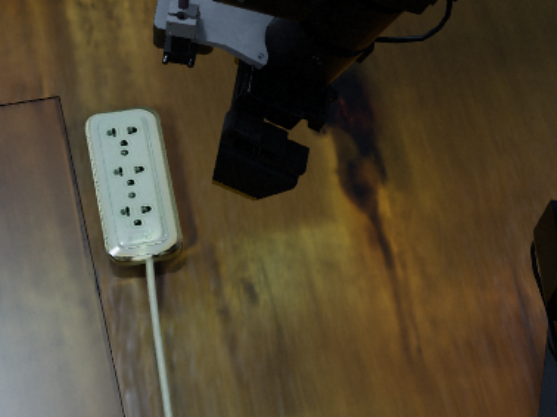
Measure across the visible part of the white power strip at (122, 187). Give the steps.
Real span ≈ 6.2 cm
Endpoints: (95, 192), (170, 179)
Span in pixels = √((170 - 95)² + (192 - 179)²) = 76 px
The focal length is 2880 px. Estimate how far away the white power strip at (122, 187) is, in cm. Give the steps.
Distance = focal length × real span / span in pixels = 2880 × 6.2 / 76 = 234.9 cm
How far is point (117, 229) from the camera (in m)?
2.310
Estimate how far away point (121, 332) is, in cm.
227.3
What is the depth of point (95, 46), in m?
2.449
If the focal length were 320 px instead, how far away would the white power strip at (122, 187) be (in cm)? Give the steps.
Distance = focal length × real span / span in pixels = 320 × 6.2 / 76 = 26.1 cm
